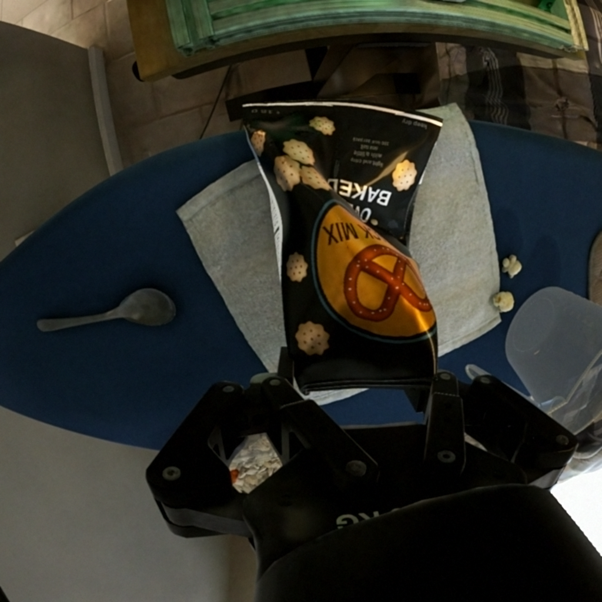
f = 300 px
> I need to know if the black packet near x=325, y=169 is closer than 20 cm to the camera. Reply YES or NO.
YES
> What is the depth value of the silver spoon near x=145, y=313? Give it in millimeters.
235 mm
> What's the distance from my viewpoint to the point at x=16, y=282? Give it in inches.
8.3 in
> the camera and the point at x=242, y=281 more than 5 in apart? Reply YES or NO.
YES
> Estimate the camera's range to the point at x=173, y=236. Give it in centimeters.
21.2 cm
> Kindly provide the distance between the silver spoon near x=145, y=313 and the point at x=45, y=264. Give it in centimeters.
11.5 cm
